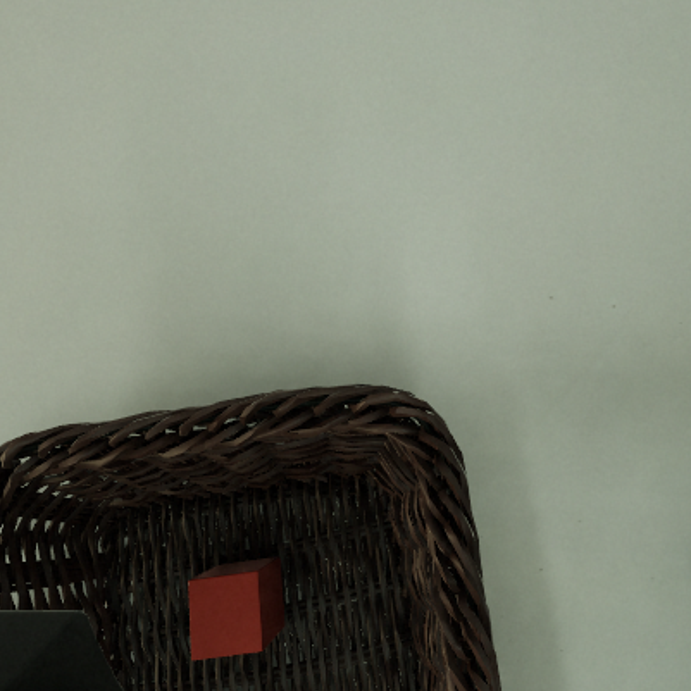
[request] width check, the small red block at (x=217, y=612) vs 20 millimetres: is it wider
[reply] Yep
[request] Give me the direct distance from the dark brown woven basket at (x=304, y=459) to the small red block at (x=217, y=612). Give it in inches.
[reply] I'd say 2.6 inches.
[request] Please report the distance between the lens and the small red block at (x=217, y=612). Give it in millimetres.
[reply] It's 194 millimetres away.
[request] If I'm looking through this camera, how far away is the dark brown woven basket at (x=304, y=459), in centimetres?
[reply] About 21.5 centimetres from the camera.
